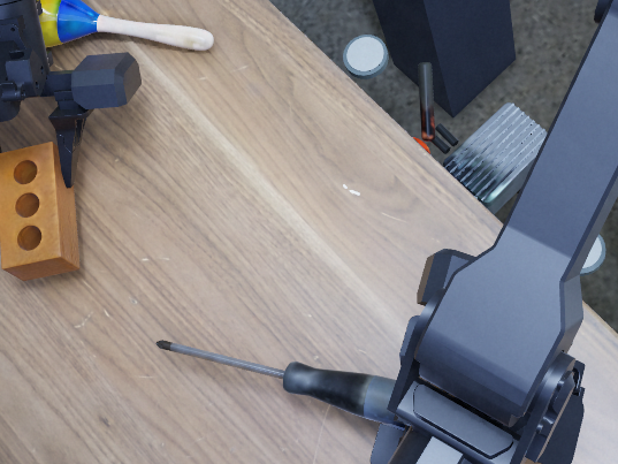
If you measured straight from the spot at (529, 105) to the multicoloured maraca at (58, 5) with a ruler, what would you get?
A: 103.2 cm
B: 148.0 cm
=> A
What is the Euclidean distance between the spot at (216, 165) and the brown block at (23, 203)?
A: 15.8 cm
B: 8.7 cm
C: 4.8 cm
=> A
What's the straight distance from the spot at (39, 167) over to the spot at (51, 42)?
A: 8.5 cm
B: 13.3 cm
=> B
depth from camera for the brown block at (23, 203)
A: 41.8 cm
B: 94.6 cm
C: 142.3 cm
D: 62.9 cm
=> B
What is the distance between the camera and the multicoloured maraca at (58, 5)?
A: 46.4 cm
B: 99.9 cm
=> B
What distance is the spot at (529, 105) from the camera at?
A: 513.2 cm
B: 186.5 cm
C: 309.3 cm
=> B
